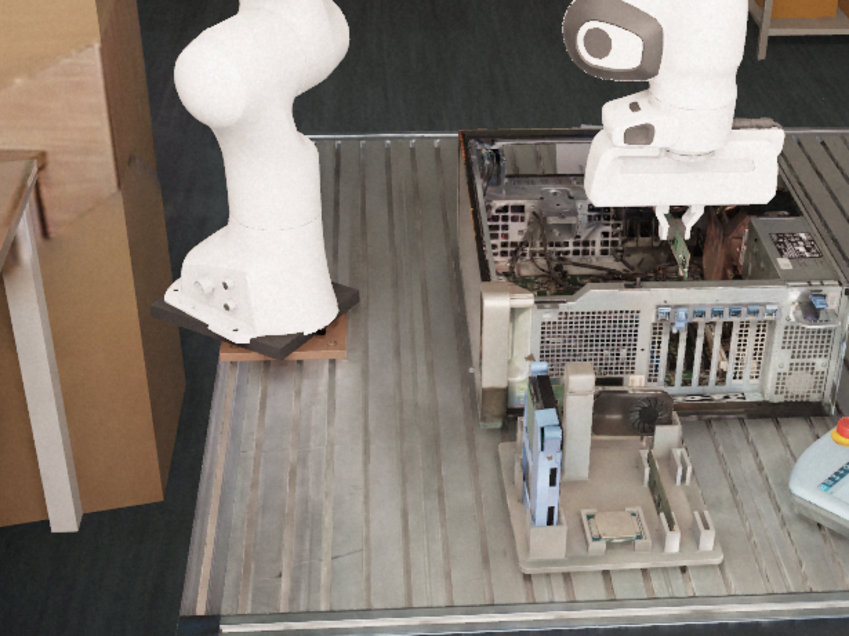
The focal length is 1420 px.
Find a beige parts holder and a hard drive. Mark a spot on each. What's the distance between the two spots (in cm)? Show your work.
Beige parts holder: pixel (624, 462), depth: about 157.4 cm
Hard drive: pixel (536, 466), depth: about 139.1 cm
Gap in the image plane: about 10.3 cm
Depth gap = 157.4 - 139.1 = 18.3 cm
Distance = sqrt(gap in the image plane^2 + depth gap^2) = sqrt(10.3^2 + 18.3^2) = 21.0 cm
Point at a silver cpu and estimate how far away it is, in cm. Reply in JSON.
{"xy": [623, 522], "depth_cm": 146.2}
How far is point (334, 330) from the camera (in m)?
1.785
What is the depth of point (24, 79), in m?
2.310
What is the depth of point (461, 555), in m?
1.446
